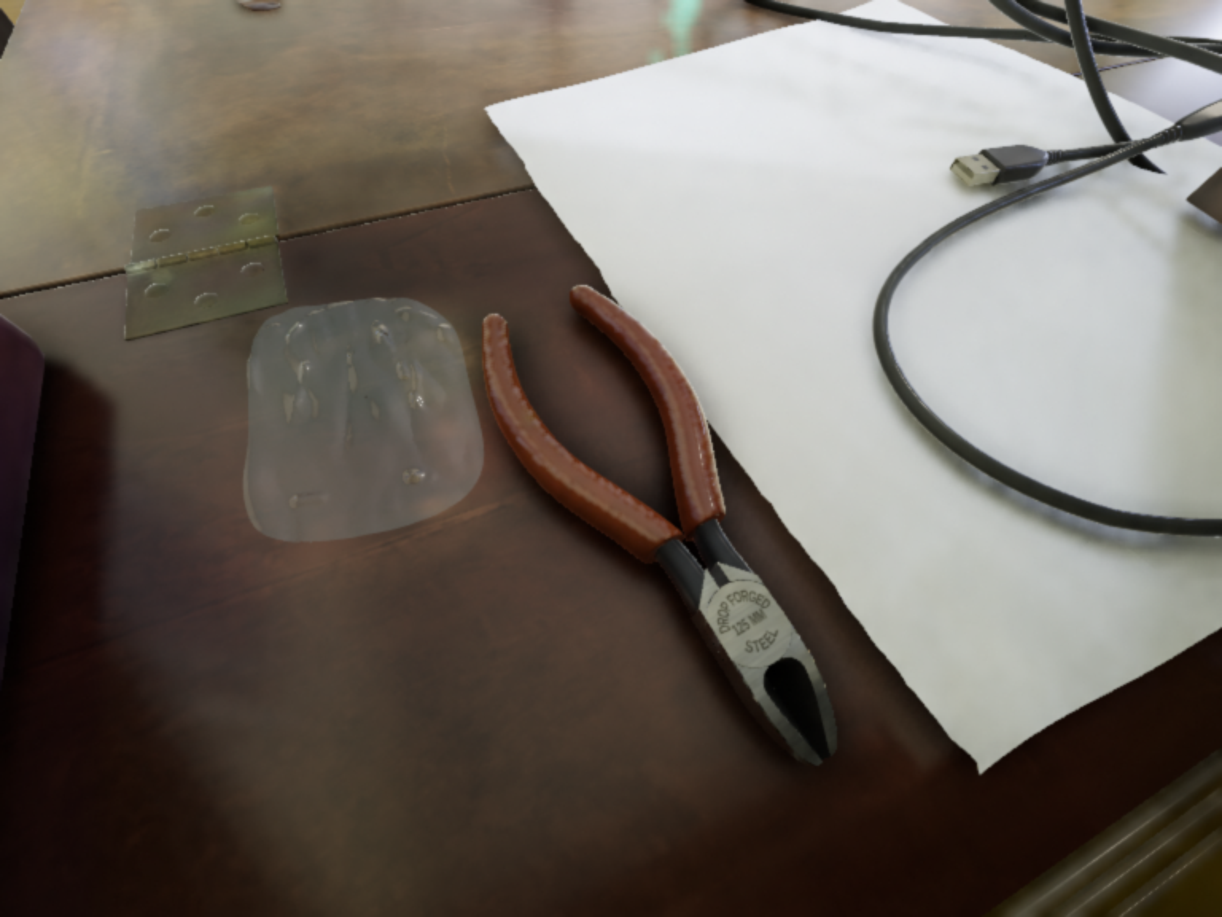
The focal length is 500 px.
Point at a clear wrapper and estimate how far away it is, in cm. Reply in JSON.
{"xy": [333, 451], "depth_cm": 12.1}
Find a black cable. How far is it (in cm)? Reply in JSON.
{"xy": [1025, 13], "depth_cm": 18.9}
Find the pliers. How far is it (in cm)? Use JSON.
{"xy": [750, 658], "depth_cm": 9.3}
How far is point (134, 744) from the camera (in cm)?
9.3
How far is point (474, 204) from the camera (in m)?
0.17
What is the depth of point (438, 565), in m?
0.11
